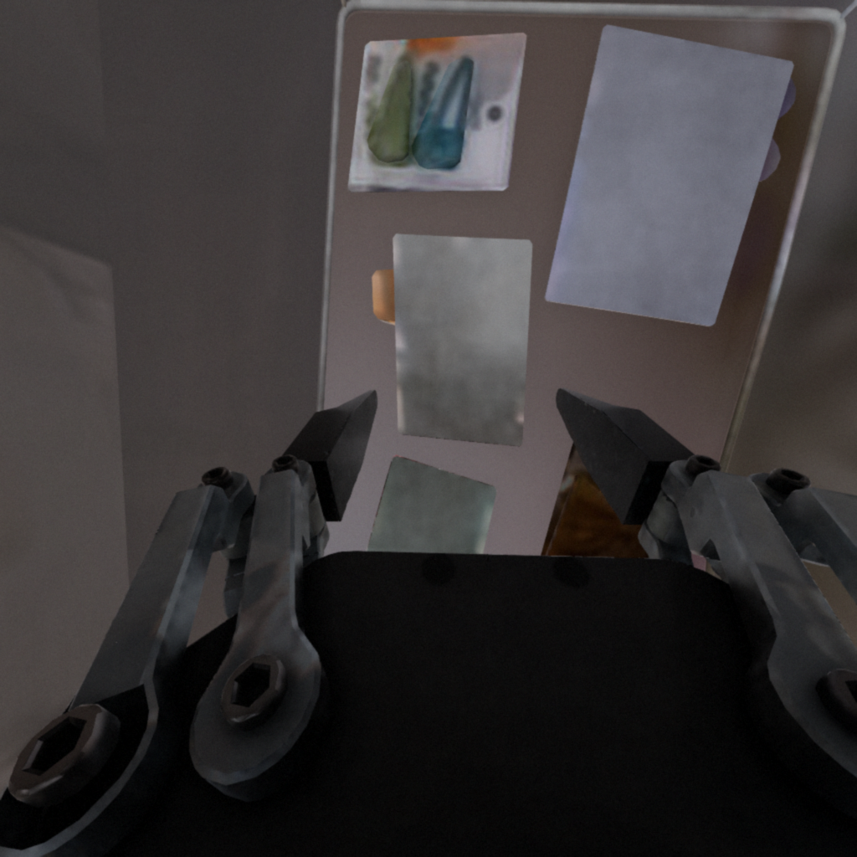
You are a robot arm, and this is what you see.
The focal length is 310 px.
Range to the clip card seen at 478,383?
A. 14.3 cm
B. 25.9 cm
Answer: A.
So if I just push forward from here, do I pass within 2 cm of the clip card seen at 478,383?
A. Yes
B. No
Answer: A.
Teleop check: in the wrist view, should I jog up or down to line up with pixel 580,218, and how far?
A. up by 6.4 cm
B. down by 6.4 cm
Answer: A.
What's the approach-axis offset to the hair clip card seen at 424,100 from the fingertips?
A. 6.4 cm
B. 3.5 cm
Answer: A.
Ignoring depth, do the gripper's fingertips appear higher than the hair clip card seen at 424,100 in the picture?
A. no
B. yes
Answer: A.
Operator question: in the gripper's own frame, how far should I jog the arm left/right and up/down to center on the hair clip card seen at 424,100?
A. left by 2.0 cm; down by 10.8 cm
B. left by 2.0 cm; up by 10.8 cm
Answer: B.
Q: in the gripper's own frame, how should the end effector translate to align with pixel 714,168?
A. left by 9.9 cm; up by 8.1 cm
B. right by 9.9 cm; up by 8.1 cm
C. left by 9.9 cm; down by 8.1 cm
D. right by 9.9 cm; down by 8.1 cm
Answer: B.
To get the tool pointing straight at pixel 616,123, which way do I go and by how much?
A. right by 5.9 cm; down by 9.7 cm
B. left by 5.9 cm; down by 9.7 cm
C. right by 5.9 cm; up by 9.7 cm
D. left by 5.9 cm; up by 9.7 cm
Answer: C.
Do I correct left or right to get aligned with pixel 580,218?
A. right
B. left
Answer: A.
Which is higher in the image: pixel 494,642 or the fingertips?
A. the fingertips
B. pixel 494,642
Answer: A.
